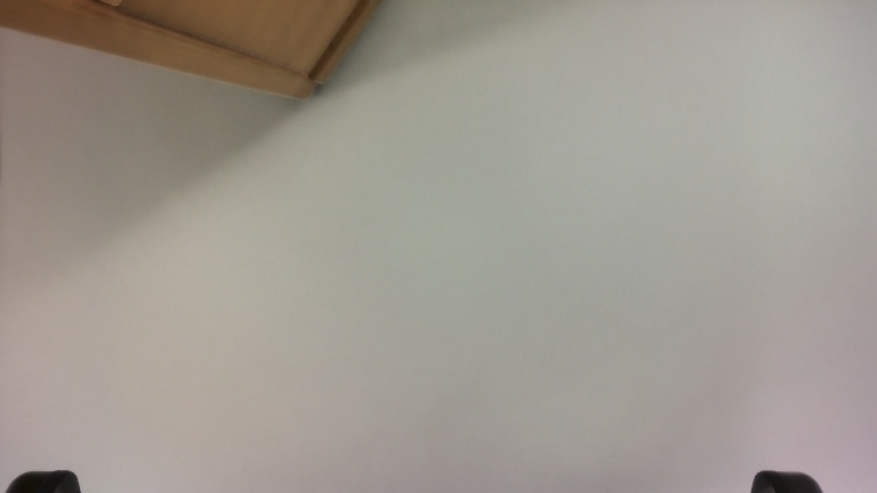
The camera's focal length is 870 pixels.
### how far should the hand go to the side and up or down to be in front of pixel column 185, row 5
left 7.4 cm, then up 3.5 cm

### Is pixel column 342, row 458 less than 17 cm from where the fingers end? (Y/N)
N

### In this wrist-cam shot, is pixel column 149, row 70 on the left or the right side of the fingers?
left

